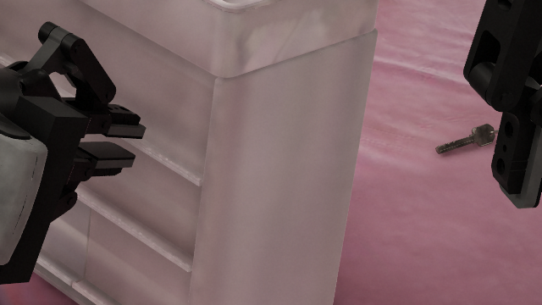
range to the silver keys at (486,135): 141.3 cm
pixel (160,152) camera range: 105.2 cm
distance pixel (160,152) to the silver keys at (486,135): 43.0 cm
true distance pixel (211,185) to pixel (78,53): 11.8 cm
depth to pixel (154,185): 107.3 cm
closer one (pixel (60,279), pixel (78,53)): Pixel (78,53)
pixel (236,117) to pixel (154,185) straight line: 8.6 cm
